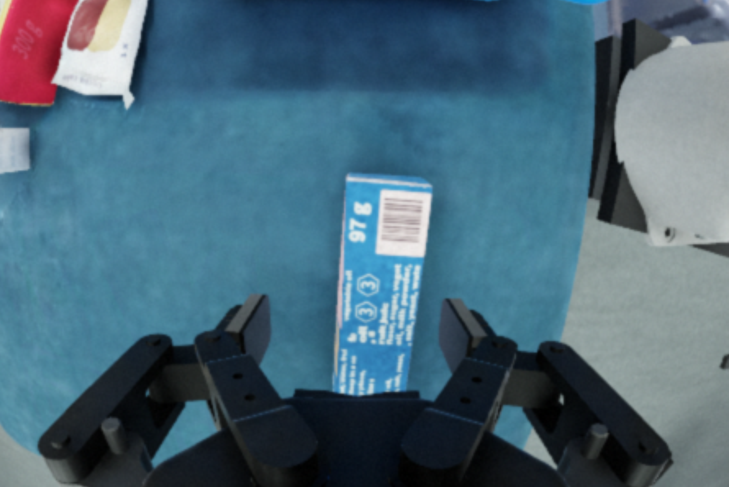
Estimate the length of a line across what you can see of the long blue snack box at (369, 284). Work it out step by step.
Physical span ≈ 4.7 cm
Opposite edges: (339, 282), (419, 288)
Span in the image = √((419 - 339)² + (288 - 282)²) = 80 px
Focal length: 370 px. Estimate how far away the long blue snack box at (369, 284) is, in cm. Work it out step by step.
Distance from the camera = focal length · physical span / span in the image = 370 · 4.7 / 80 = 21.7 cm
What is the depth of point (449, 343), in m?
0.14
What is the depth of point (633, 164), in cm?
21.8
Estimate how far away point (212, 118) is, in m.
0.23
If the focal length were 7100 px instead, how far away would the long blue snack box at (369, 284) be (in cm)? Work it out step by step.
Distance from the camera = focal length · physical span / span in the image = 7100 · 4.7 / 80 = 417.1 cm
